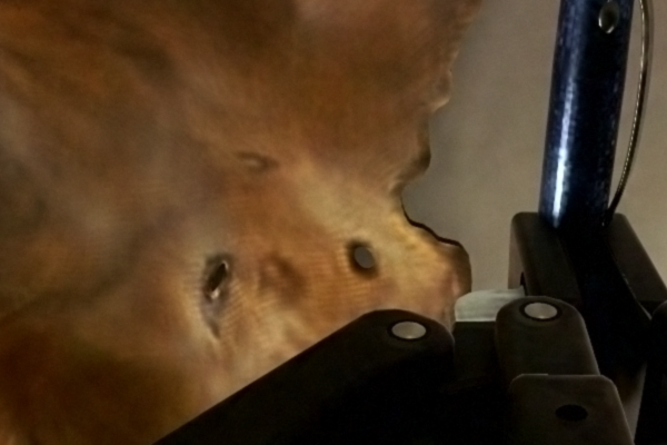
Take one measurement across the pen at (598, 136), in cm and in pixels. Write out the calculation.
Physical size ≈ 1.5 cm
Opposite edges: (545, 130), (640, 142)
Apparent size = √((640 − 545)² + (142 − 130)²) = 96 px
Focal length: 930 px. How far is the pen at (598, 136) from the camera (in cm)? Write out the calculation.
Distance = focal length × physical size / apparent size = 930 × 1.5 / 96 = 14.5 cm
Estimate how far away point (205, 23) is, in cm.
21.2
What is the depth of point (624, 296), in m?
0.139
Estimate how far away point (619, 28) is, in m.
0.141
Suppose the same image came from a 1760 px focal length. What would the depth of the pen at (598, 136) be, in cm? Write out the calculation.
Distance = focal length × physical size / apparent size = 1760 × 1.5 / 96 = 27.5 cm
